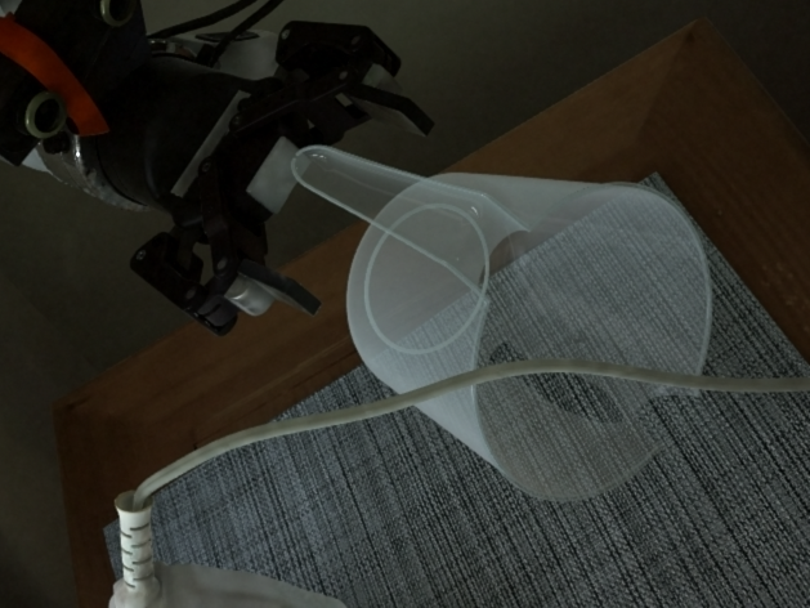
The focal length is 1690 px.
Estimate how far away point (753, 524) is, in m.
0.676
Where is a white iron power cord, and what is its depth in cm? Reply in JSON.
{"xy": [797, 381], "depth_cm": 64.5}
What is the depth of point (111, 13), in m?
0.784
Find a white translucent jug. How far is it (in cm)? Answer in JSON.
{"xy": [453, 276], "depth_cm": 68.3}
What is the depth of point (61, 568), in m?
1.051
